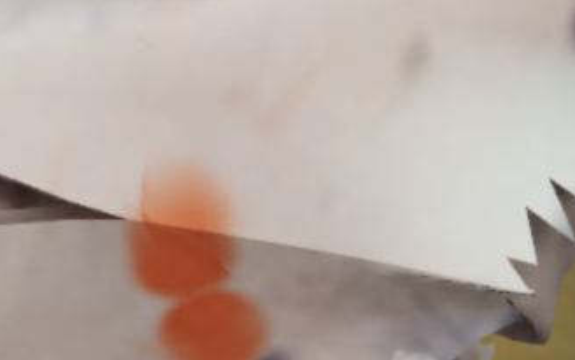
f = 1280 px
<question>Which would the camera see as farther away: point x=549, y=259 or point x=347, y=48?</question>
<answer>point x=549, y=259</answer>
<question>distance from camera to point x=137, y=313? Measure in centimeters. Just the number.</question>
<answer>17.0</answer>
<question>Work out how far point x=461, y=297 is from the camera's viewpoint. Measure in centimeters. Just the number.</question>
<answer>16.6</answer>
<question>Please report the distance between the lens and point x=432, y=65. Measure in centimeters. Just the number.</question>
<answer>16.8</answer>
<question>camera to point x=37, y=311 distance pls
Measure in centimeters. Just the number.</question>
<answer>16.7</answer>
